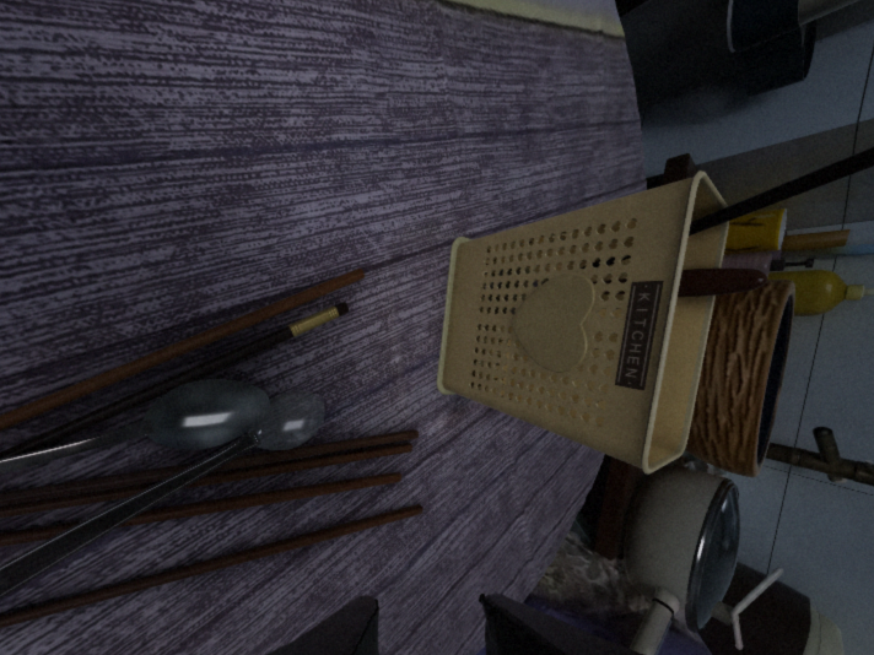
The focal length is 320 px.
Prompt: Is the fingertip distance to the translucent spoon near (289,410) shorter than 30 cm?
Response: Yes

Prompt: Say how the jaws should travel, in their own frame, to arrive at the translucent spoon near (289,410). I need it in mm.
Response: Left by 80 mm, then up by 42 mm, then forward by 130 mm

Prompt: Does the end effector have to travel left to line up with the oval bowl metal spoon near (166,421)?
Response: Yes

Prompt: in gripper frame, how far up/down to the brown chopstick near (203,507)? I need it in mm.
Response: Down by 11 mm

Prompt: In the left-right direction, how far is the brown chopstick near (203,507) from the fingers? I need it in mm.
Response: Left by 119 mm

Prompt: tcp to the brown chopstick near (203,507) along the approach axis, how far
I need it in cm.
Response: 11.2 cm

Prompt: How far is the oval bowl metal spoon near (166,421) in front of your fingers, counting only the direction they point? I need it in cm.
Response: 9.3 cm

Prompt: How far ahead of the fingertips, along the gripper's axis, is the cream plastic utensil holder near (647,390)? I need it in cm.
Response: 8.1 cm

